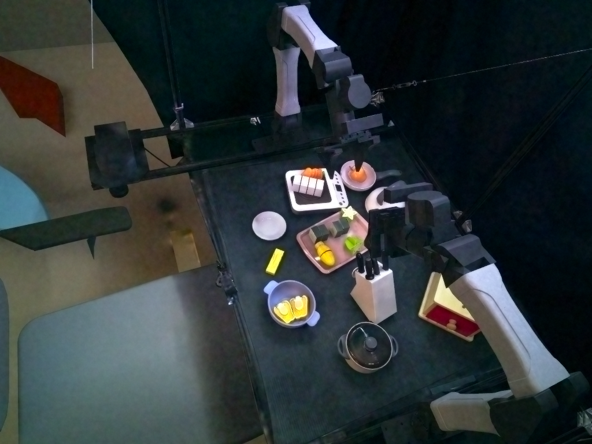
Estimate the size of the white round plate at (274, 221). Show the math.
Physical span ≈ 10.0 cm
Edge pixels: (252, 226), (286, 226)
Span in the image = 286 − 252 = 34 px
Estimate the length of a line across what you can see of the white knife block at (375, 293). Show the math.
Physical span ≈ 11.5 cm
Edge pixels: (352, 296), (394, 292)
Span in the image = √((394 − 352)² + (296 − 292)²) = 42 px
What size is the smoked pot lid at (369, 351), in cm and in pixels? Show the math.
Physical span ≈ 10.7 cm
Edge pixels: (369, 323), (369, 368)
Span in the image = 368 − 323 = 45 px
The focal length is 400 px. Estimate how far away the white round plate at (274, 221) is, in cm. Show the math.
Distance = focal length × physical span / span in the image = 400 × 10.0 / 34 = 117.6 cm
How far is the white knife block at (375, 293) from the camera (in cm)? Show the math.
Distance = focal length × physical span / span in the image = 400 × 11.5 / 42 = 109.5 cm
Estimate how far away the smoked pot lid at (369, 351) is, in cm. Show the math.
Distance = focal length × physical span / span in the image = 400 × 10.7 / 45 = 95.1 cm
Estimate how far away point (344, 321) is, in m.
1.05
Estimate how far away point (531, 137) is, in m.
0.95
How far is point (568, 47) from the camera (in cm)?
83.7
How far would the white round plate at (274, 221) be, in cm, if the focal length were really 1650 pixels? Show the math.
Distance = focal length × physical span / span in the image = 1650 × 10.0 / 34 = 485.3 cm
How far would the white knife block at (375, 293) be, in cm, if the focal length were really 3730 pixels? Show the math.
Distance = focal length × physical span / span in the image = 3730 × 11.5 / 42 = 1021.3 cm
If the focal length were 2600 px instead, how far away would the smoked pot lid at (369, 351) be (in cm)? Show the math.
Distance = focal length × physical span / span in the image = 2600 × 10.7 / 45 = 618.2 cm
